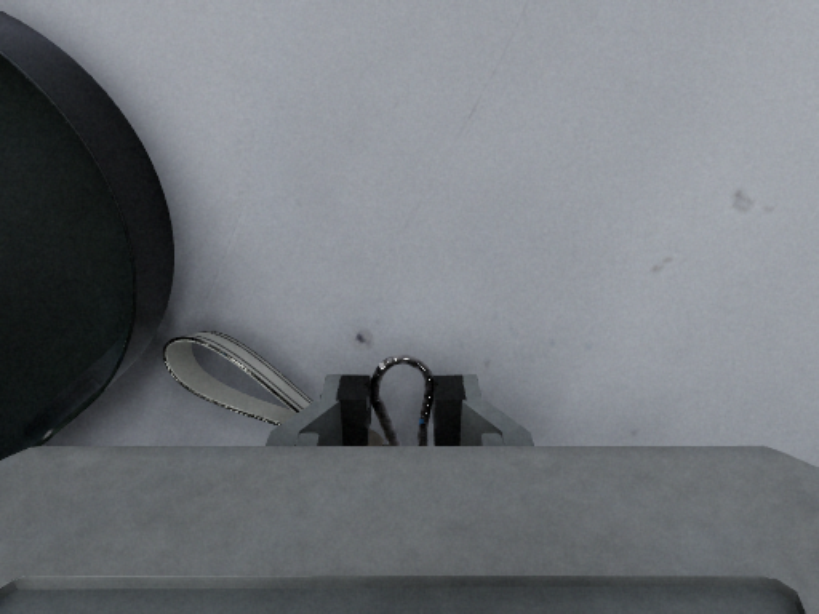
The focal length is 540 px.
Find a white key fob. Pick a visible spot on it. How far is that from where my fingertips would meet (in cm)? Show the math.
Where the fingertips would meet: at (402, 389), depth ≈ 18.6 cm
White key fob: at (280, 387), depth ≈ 19.6 cm
Forward = object depth - fingertip depth = 19.6 - 18.6 = 1.0 cm
Right of the fingertips ≈ -4.4 cm
Down from the fingertips ≈ 0.1 cm
Total distance = √(forward² + right² + down²) = √(1.0² + (-4.4)² + 0.1²) = 4.5 cm
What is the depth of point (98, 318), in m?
0.21
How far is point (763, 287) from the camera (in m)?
0.20
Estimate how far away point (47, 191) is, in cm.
19.1
